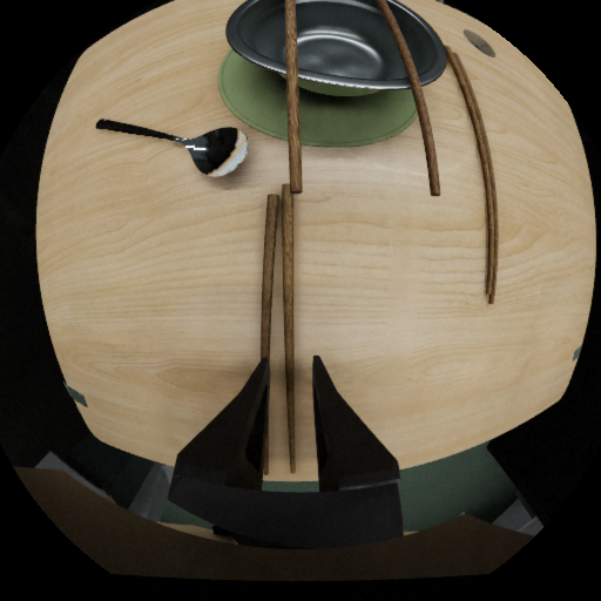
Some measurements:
the brown wooden chopstick seen at (290, 72) ahead of fingertips along the tool axis (millimeters): 34
the metal spoon distance (gripper tips) (millimeters): 145
pixel (146, 155) forward distance from tips along the gripper's pointing direction (millimeters): 87
gripper tip distance to pixel (445, 187) (millimeters): 164
